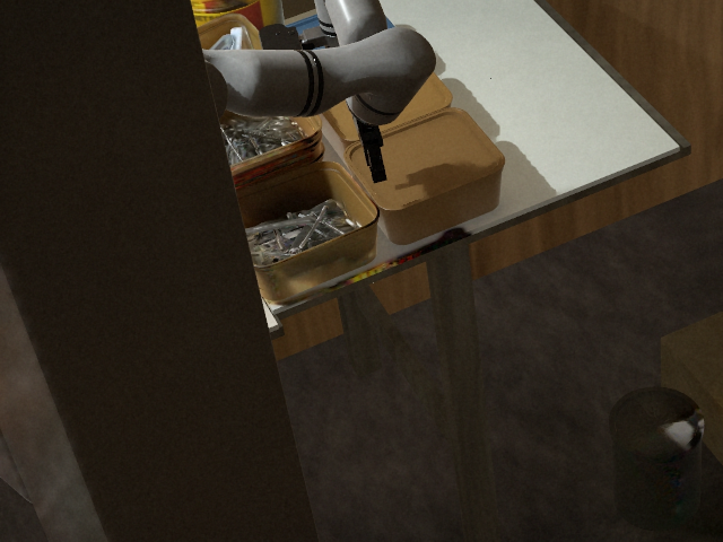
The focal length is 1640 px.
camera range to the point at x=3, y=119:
1.19 m
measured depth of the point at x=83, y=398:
1.38 m
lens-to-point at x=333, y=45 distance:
1.93 m
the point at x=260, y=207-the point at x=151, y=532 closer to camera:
the point at x=151, y=532
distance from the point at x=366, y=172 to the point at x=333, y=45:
0.25 m
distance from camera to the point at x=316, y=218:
2.15 m
